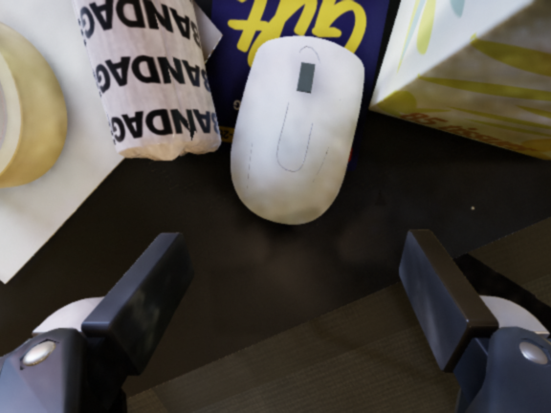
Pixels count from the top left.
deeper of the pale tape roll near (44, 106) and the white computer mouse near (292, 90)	the pale tape roll
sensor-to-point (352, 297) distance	6.5 inches
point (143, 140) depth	4.4 inches
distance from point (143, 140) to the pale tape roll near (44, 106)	3.1 inches
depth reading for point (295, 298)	6.7 inches
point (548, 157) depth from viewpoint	4.8 inches
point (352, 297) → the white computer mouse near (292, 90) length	5.3 inches
